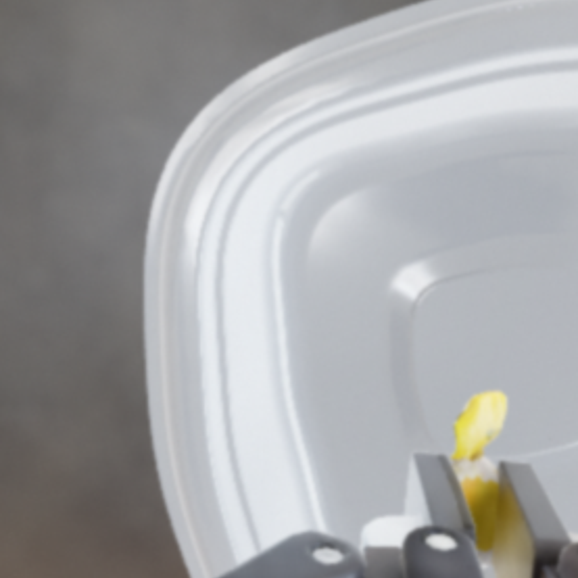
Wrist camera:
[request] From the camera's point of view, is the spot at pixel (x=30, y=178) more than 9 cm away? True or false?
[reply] true
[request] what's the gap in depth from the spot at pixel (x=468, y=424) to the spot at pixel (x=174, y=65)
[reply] ~5.2 cm
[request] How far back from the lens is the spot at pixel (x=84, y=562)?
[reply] ~23.0 cm
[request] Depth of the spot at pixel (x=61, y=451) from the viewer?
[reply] ~22.4 cm
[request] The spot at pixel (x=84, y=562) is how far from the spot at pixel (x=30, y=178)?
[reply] ~11.5 cm
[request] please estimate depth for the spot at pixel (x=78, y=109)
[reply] ~20.6 cm
